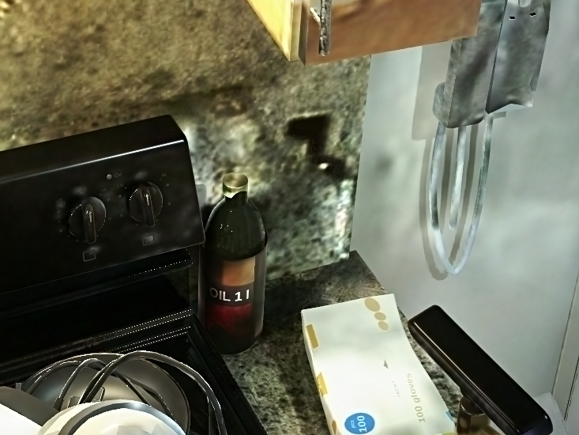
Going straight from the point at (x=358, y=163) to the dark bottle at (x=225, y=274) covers 26 cm.
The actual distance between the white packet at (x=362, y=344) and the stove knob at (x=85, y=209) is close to 42 cm.
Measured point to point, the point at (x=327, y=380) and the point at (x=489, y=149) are 45 cm apart.
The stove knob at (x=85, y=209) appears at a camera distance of 181 cm.
